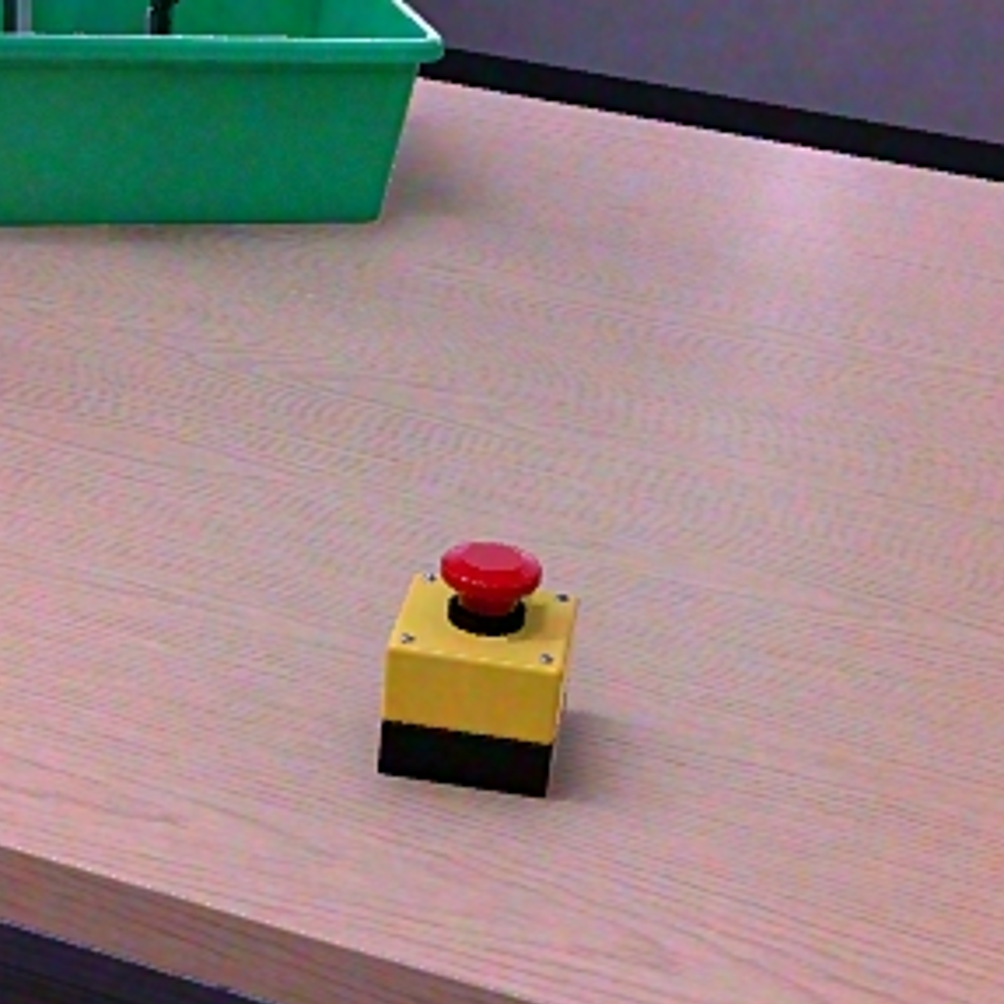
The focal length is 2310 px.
Judging by eye, the stop button is 87.5 centimetres from the camera.
The estimated width of the stop button is 7.1 centimetres.
